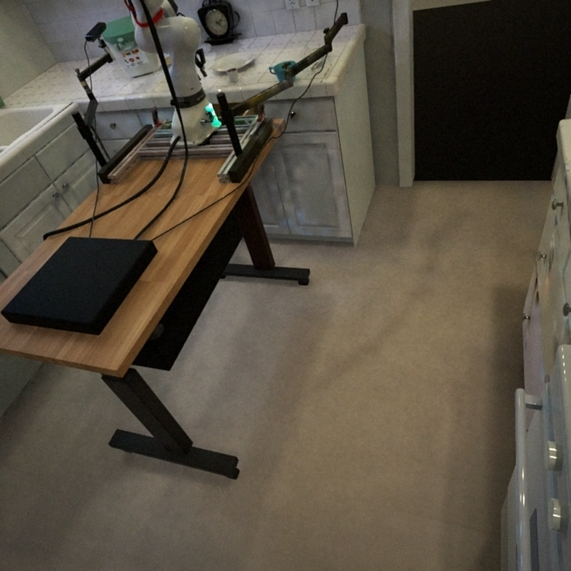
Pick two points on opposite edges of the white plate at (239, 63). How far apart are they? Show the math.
Physical size ≈ 21.0 cm
Opposite edges: (211, 67), (254, 56)
Apparent size = √((254 - 211)² + (67 - 56)²) = 44 px
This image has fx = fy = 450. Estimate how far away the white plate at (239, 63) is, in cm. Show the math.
Distance = focal length · physical size / apparent size = 450 · 21.0 / 44 = 214.8 cm
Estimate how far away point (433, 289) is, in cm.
215.4
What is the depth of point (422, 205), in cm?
260.2
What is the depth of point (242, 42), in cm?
237.9
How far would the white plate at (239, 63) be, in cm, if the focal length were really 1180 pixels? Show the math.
Distance = focal length · physical size / apparent size = 1180 · 21.0 / 44 = 563.2 cm
